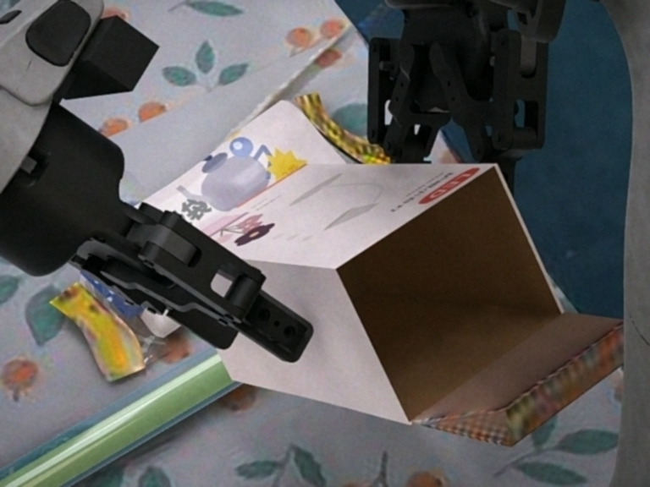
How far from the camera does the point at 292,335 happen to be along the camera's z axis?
2.804 feet

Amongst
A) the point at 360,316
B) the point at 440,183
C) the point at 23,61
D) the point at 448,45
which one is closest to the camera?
the point at 23,61

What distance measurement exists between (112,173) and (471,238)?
0.192 metres

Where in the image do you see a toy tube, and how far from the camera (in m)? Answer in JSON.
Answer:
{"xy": [90, 456], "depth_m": 1.032}

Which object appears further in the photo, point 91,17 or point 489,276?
point 489,276

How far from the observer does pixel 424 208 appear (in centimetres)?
83.3

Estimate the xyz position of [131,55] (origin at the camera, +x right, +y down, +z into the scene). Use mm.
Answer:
(-88, -86, 815)

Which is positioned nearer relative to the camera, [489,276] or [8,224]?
[8,224]

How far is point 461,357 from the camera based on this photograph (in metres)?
0.878

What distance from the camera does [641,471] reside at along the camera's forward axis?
1.634ft

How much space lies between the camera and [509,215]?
2.824ft

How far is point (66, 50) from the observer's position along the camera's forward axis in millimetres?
813

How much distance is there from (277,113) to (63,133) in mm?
365

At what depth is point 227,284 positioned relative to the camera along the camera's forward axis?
0.933 meters

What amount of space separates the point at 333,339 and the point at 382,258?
155 mm

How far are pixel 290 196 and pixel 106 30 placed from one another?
19.1 cm

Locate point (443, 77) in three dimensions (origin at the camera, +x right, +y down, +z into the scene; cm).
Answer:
(6.1, -8.5, 91.7)

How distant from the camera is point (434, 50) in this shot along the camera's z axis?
0.920 metres
